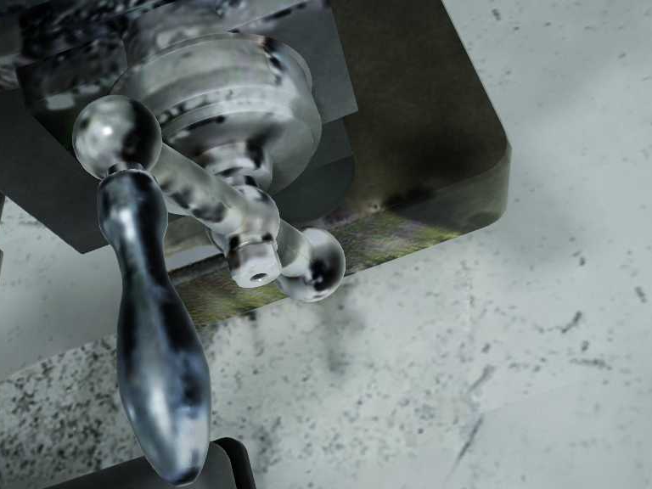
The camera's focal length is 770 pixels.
Input: Range to point (169, 383) in millimetres? Digits only.
Output: 199
Input: What's the distance from my viewpoint to point (235, 176) in millimetres? Digits only.
Output: 317
Input: hey which is further back, point (148, 137) or point (173, 414)
Output: point (148, 137)
Input: Please determine how far apart point (169, 383) and point (137, 322) are. Report lengths in millimetres. Digits only.
Output: 20
Input: What distance separates point (137, 322) from the camera in millimetres? Digits only.
Output: 208
